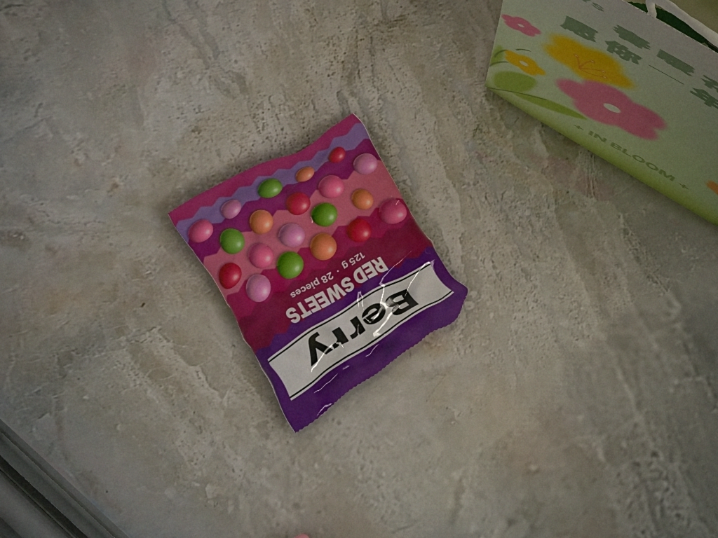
How far away from the viewer does the purple snack bag seen at 265,243 sit? (Unit: cm) Leave out the unit.
86.2
please estimate depth for point 195,185
(Unit: cm) Leave out the unit.
90.3
Tell me the distance from the viewpoint to point 183,95. (Unit: cm) Leave out the unit.
91.3
